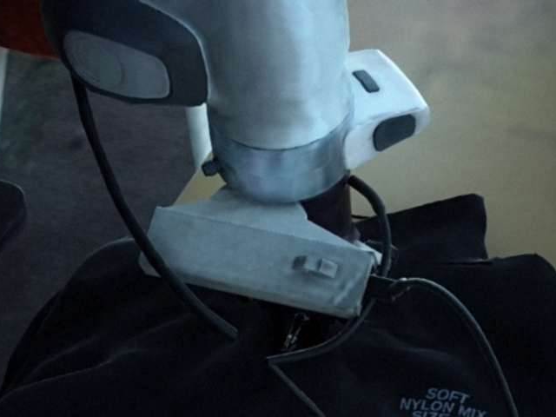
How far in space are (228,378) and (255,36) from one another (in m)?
0.318

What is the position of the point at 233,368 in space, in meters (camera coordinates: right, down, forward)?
(-0.031, 0.110, 1.121)

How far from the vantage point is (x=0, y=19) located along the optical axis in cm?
214.2

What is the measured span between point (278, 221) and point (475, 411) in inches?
8.32

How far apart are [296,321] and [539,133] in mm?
332

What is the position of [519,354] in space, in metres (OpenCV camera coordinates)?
(0.162, 0.098, 1.096)

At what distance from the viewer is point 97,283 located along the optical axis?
46.52 inches

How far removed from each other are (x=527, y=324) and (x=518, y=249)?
15.6 centimetres

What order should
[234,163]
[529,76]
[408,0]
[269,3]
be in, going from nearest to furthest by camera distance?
[269,3] → [234,163] → [529,76] → [408,0]

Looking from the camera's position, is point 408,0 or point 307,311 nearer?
point 307,311

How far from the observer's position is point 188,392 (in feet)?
3.632

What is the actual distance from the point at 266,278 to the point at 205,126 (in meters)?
1.379

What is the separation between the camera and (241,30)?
0.880 metres

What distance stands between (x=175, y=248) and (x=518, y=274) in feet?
0.916

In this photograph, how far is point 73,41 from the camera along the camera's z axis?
927 millimetres

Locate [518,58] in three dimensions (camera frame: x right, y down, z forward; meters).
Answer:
(0.213, -0.133, 1.447)

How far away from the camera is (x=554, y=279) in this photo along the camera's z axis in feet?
3.662

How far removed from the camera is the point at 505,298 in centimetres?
111.8

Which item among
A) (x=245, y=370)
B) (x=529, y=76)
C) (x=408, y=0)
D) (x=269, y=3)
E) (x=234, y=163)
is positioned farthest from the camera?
(x=408, y=0)

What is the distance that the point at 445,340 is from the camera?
1126 millimetres

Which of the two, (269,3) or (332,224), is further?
(332,224)

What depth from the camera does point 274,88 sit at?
2.971ft

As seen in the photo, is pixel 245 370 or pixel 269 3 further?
pixel 245 370
